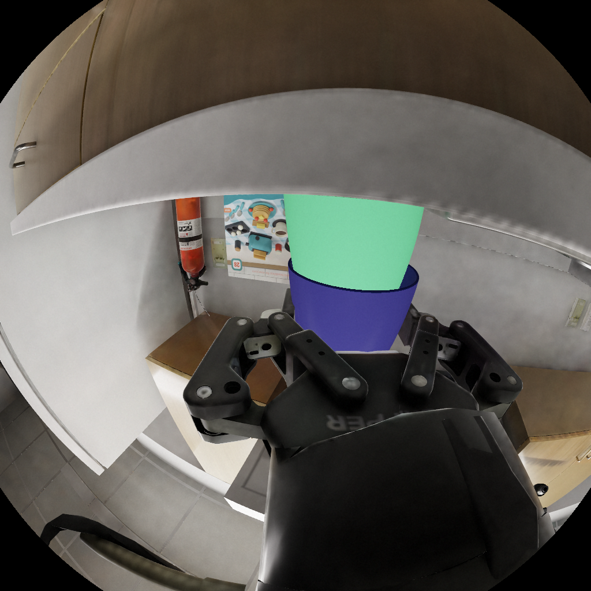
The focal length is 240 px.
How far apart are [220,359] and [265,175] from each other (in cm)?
6.9

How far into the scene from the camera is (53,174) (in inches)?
5.15

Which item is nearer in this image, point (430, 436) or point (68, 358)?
point (430, 436)

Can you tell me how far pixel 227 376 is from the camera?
82mm

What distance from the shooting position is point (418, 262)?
63.9cm

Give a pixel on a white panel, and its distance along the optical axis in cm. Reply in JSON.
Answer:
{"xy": [66, 438], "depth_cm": 41.8}

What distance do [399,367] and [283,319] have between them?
60 mm

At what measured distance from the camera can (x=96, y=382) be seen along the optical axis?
0.559 m

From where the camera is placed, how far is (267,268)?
60.4cm

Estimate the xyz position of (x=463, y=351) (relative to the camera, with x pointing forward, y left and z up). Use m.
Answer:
(0.116, -0.098, -0.033)

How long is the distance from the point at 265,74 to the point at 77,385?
2.806ft

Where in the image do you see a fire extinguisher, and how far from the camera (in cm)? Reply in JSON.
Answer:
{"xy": [189, 262], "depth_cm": 77.5}

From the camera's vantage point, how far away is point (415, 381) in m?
0.073

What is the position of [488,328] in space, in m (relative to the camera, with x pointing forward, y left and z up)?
(0.626, -0.643, -0.111)

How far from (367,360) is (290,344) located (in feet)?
0.108

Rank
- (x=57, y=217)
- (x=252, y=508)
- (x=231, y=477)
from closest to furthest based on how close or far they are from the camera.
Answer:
(x=57, y=217) → (x=252, y=508) → (x=231, y=477)

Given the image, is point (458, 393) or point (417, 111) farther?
point (458, 393)

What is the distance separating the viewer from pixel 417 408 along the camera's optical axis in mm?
70

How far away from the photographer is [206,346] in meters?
0.775
